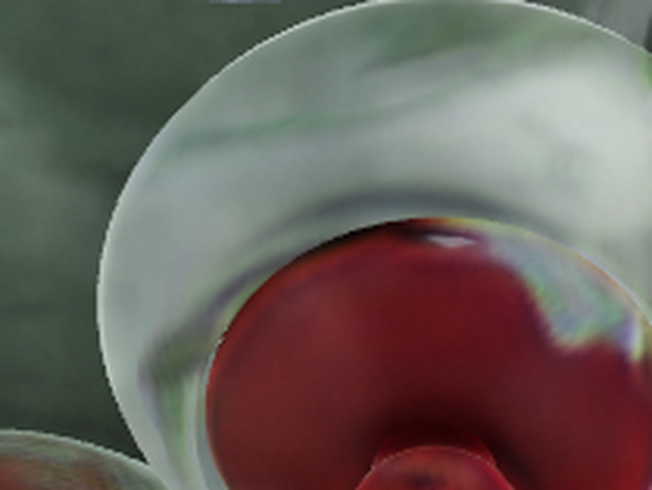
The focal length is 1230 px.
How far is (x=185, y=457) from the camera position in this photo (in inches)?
8.79

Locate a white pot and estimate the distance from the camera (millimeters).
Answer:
(301,154), 200 millimeters

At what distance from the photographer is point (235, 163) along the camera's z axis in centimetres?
20.6

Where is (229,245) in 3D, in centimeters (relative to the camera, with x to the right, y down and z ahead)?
(-1.6, 0.0, 20.4)

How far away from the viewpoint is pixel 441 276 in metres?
0.18

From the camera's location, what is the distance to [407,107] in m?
0.20

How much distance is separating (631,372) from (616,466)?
0.02 m

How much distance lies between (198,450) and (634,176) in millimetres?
85

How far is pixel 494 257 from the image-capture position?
18.1 cm

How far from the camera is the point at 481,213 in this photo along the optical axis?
0.19 meters

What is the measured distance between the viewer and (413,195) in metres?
0.19

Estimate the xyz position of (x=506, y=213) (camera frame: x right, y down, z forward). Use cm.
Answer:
(2.8, -0.5, 19.0)

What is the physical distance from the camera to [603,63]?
204mm

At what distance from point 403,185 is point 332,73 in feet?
0.08

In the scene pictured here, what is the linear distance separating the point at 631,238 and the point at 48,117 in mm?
134

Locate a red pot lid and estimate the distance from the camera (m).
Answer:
[541,391], 0.186 m
